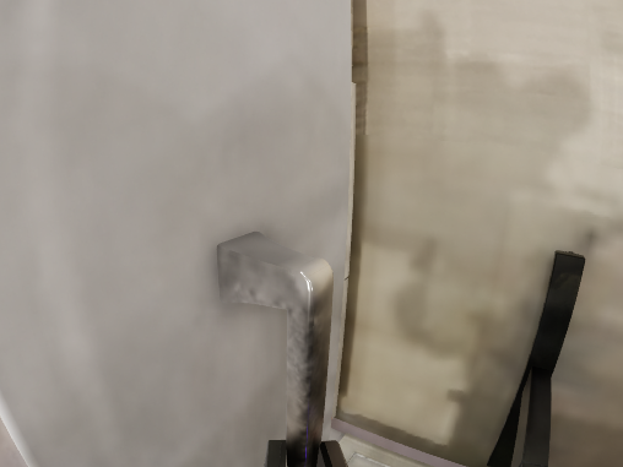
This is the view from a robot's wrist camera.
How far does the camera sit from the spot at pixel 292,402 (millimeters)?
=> The camera is 106 millimeters from the spot at pixel 292,402.
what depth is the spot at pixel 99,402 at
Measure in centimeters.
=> Around 7.4 centimeters.
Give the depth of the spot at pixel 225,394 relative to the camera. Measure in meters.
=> The spot at pixel 225,394 sits about 0.117 meters away.
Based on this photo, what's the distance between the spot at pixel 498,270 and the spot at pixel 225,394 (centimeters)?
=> Best guess: 81.9 centimeters.
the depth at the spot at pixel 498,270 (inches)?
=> It's about 31.0 inches away.
